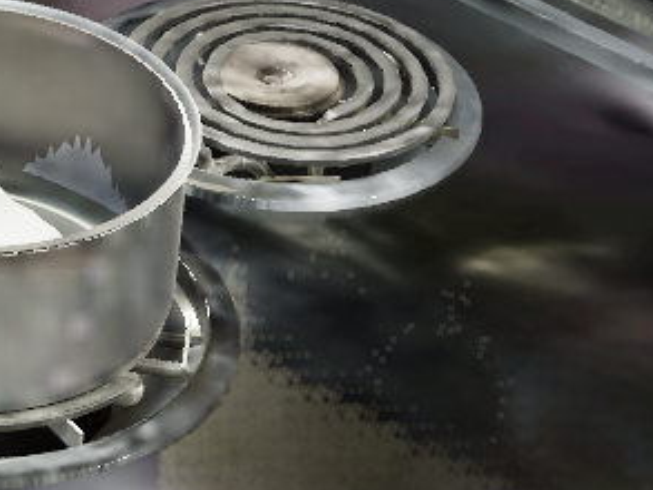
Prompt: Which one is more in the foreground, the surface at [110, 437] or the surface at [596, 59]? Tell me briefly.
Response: The closer one is the surface at [110, 437].

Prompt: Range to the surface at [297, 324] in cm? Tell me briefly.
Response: It's 191cm away.

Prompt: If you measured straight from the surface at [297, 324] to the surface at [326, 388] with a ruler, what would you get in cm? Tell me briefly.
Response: The distance is about 5cm.

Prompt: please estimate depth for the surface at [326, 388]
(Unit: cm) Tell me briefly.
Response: About 187cm from the camera.

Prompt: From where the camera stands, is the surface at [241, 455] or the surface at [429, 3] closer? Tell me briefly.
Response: The surface at [241, 455] is closer to the camera.

